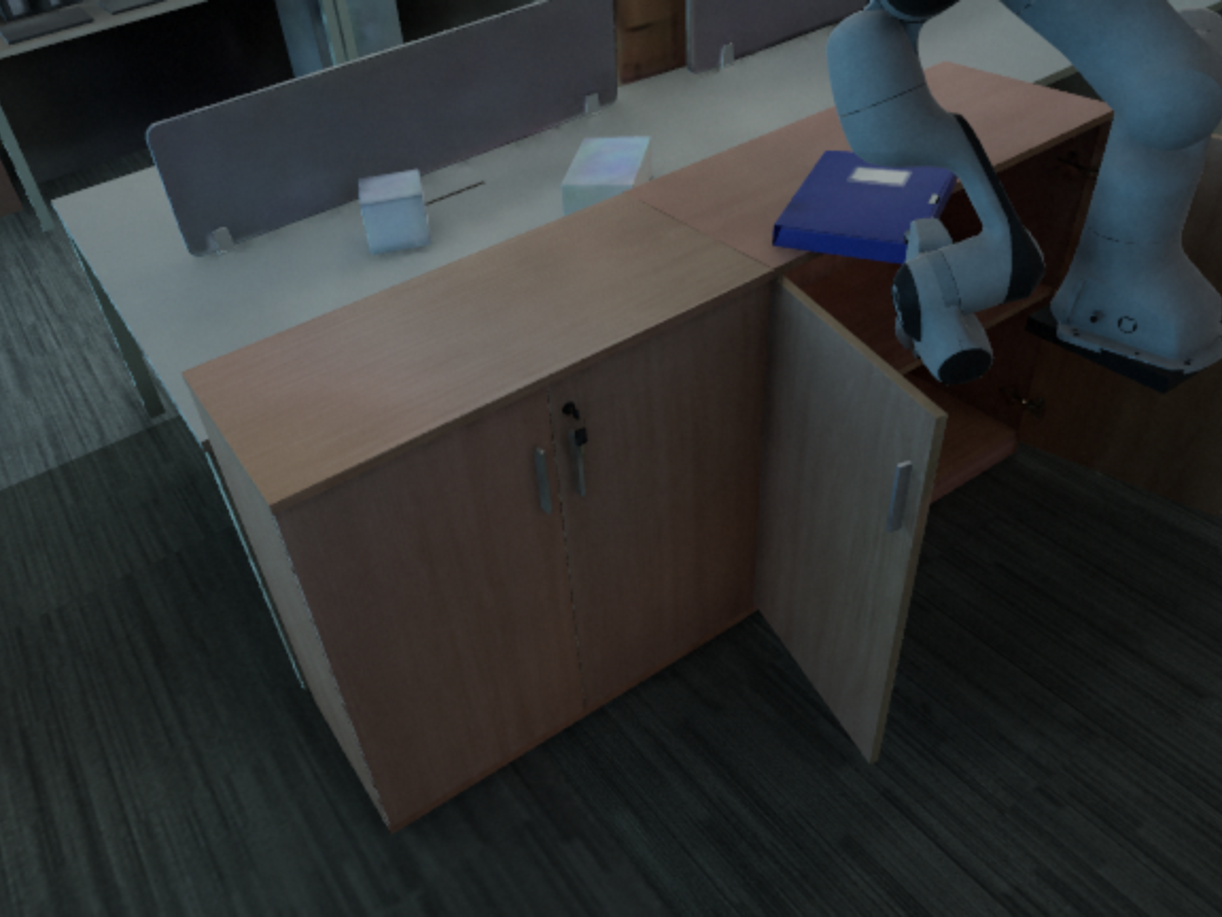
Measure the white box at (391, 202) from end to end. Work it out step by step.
True size ≈ 17.4 cm
Edge pixels: (387, 174), (400, 249)
Size in the image = √((400 − 387)² + (249 − 174)²) = 76 px
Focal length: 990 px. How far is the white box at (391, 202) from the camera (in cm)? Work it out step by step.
Distance from the camera = focal length × true size ÷ size in the image = 990 × 17.4 ÷ 76 = 226.7 cm
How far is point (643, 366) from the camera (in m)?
1.587
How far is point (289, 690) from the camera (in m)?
2.217
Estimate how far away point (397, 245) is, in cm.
216.4
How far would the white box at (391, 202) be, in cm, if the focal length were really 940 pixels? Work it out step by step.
Distance from the camera = focal length × true size ÷ size in the image = 940 × 17.4 ÷ 76 = 215.2 cm
